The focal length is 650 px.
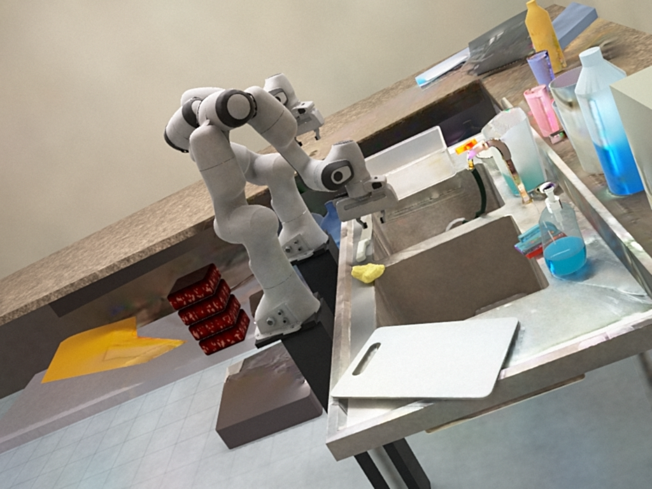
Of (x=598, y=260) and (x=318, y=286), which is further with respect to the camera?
(x=318, y=286)

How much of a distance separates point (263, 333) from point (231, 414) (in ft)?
4.342

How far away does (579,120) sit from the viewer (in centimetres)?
172.7

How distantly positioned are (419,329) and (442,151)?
928 millimetres

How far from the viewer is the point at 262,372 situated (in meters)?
3.358

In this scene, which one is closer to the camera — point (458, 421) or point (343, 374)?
point (343, 374)

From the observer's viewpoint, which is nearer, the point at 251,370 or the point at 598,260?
the point at 598,260

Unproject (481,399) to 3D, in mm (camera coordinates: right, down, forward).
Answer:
(304, 302, 1264)

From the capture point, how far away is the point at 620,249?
4.608ft

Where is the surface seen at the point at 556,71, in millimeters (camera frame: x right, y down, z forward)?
(967, -725, 2716)

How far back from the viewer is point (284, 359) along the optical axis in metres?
3.357

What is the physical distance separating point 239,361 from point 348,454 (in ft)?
7.385

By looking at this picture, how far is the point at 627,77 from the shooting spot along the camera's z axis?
4.166ft

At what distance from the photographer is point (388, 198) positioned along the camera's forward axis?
2066mm

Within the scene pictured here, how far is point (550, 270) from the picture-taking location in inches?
60.46

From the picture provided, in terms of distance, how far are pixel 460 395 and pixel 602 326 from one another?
318 mm

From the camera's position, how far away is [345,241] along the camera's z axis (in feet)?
7.571

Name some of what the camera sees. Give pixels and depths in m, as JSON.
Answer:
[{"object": "soap dispenser bottle", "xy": [573, 250], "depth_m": 1.473}, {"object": "yellow bottle", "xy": [535, 20], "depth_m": 2.638}, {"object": "white cutting board", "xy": [400, 372], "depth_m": 1.465}]
